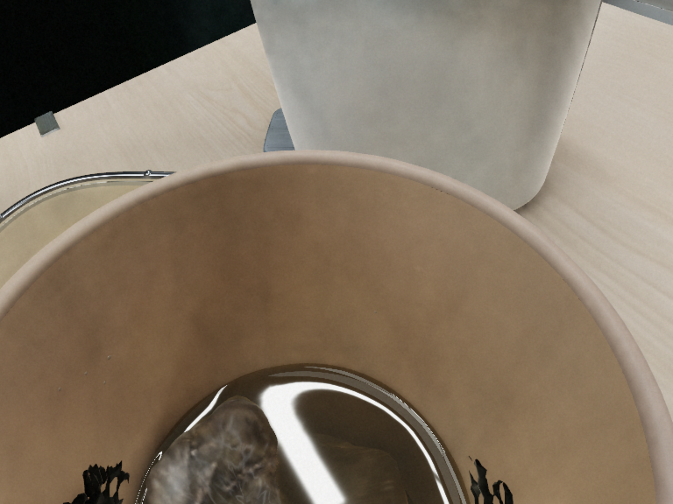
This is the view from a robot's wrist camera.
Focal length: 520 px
<question>Estimate how far from the lens pixel [66, 79] is. Reply in plain English.</question>
<answer>1523 millimetres or so.</answer>
<question>What's the depth to pixel [33, 422]? Reply in plain English.</question>
<answer>Looks like 62 millimetres.</answer>
<question>how far pixel [33, 422] from pixel [324, 101]
Reply in plain English.</question>
<answer>Estimated: 260 millimetres.</answer>
<question>Need depth of pixel [422, 177] from the camera. Reply in plain English.</question>
<answer>That's 72 millimetres.</answer>
<question>Does the camera see pixel [324, 101] from a shorter distance than pixel [106, 369]?</question>
<answer>no</answer>
